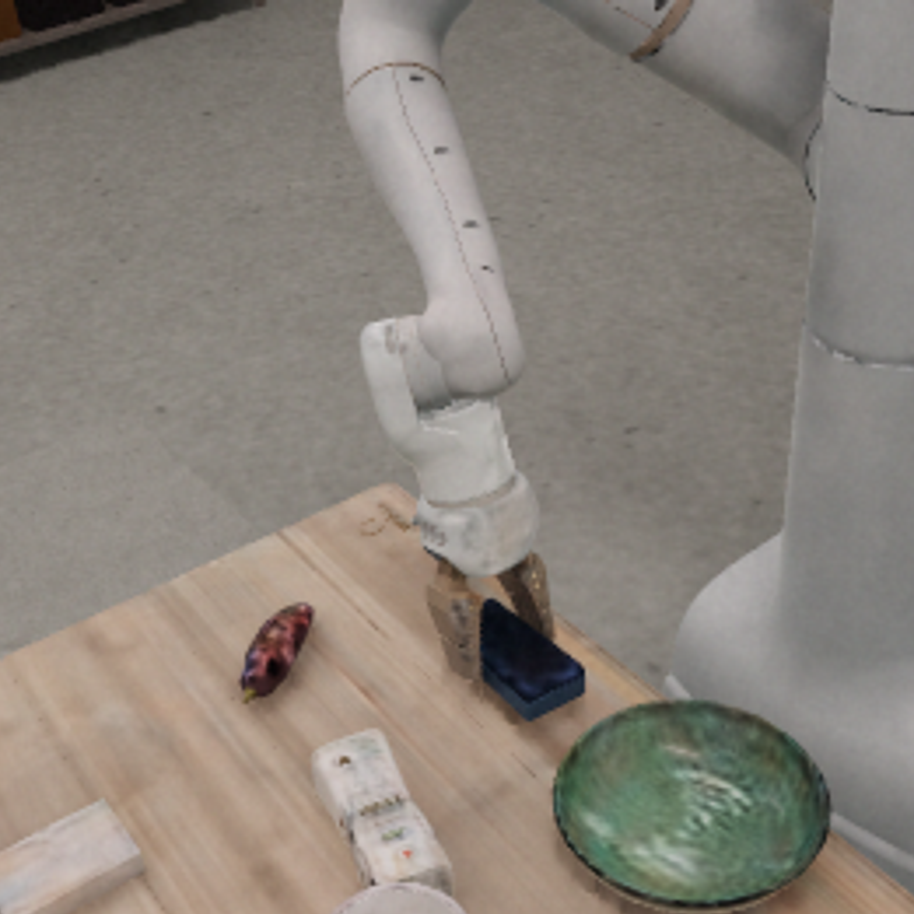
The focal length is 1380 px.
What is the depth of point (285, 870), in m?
1.093
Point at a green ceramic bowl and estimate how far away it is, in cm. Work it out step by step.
Position in the image: (677, 786)
Edge pixels: (553, 805), (829, 805)
Apparent size = 829 - 553 = 276 px
True size: about 20.3 cm
Distance from the camera = focal length * true size / apparent size = 1380 * 20.3 / 276 = 101.5 cm
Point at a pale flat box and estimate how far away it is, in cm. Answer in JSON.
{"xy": [75, 842], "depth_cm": 111.3}
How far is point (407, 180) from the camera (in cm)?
112.7
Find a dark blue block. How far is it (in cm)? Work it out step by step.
Position in the image: (530, 681)
Edge pixels: (498, 693), (542, 634)
Apparent size = sqrt((542 - 498)^2 + (693 - 634)^2) = 74 px
True size: about 6.5 cm
Distance from the camera = focal length * true size / apparent size = 1380 * 6.5 / 74 = 121.2 cm
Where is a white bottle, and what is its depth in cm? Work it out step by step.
Position in the image: (362, 786)
Edge pixels: (346, 841), (416, 809)
Apparent size = sqrt((416 - 346)^2 + (841 - 809)^2) = 77 px
True size: about 5.8 cm
Distance from the camera = focal length * true size / apparent size = 1380 * 5.8 / 77 = 103.9 cm
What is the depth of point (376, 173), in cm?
116.0
